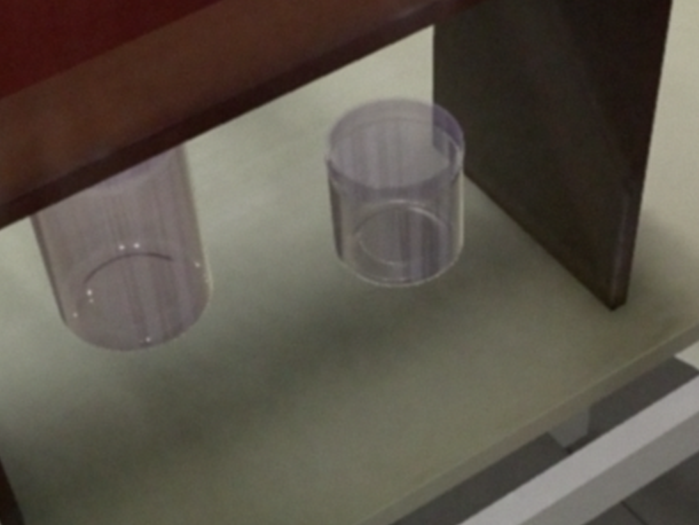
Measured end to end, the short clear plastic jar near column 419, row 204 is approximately 0.113 m.
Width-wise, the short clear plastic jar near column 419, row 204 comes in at 0.078 m.
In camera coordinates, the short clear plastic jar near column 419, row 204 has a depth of 0.884 m.
